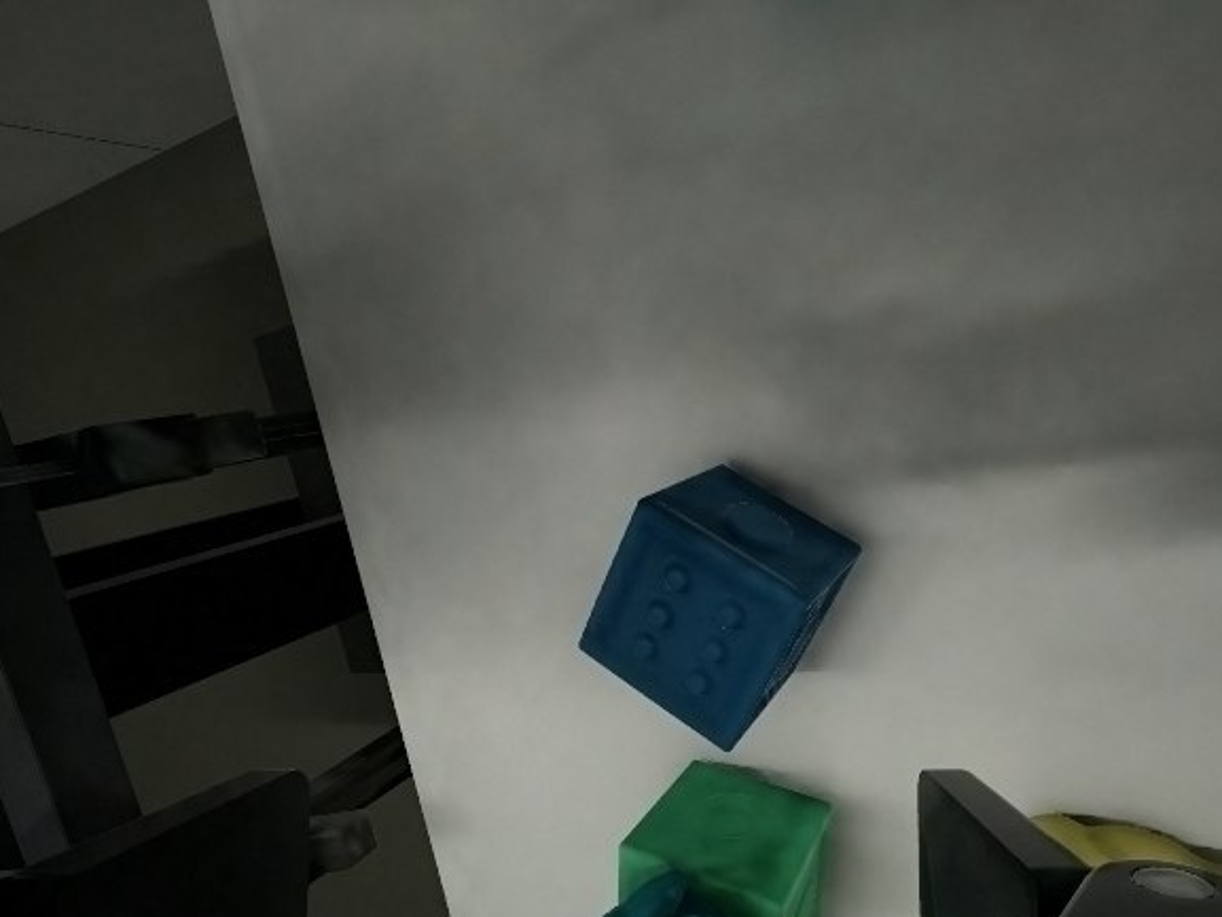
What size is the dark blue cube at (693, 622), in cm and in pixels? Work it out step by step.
Real size ≈ 7.4 cm
Endpoints: (649, 698), (770, 493)
Apparent size = √((770 - 649)² + (698 - 493)²) = 238 px
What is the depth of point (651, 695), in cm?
22.5
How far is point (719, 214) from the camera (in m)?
0.24
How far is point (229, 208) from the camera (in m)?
1.39
